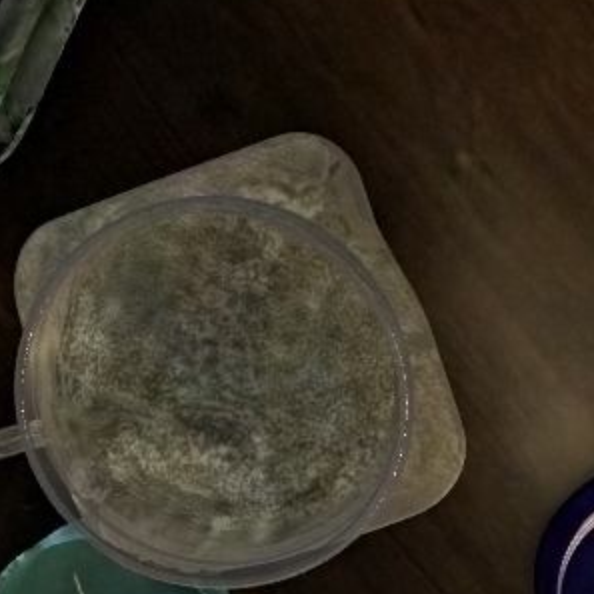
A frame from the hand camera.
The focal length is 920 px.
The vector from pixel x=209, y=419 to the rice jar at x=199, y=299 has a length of 3.0 centimetres.
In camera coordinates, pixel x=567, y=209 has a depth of 33.4 centimetres.
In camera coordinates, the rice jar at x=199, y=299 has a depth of 22.6 centimetres.
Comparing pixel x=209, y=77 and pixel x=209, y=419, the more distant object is pixel x=209, y=77.
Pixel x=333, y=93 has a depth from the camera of 33.4 centimetres.
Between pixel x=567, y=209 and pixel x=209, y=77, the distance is 13.5 centimetres.
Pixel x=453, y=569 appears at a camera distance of 35.3 centimetres.
